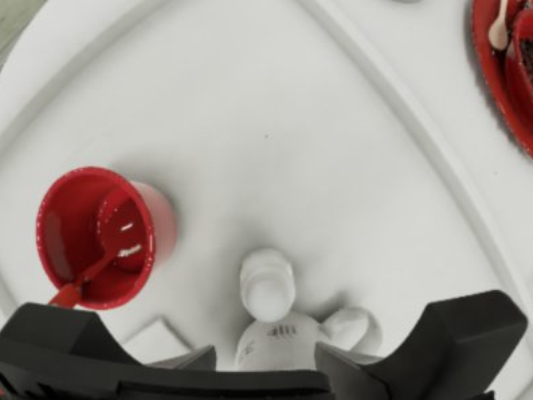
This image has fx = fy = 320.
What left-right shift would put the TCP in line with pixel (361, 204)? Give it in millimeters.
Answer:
Right: 83 mm
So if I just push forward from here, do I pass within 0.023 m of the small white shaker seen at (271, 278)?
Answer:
Yes
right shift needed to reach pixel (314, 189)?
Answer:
Yes
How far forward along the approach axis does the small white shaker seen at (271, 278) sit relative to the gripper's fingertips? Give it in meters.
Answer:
~0.050 m
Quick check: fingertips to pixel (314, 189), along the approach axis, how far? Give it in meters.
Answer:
~0.131 m
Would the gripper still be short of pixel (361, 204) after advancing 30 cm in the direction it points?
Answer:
No
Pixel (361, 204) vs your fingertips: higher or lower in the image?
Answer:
Higher
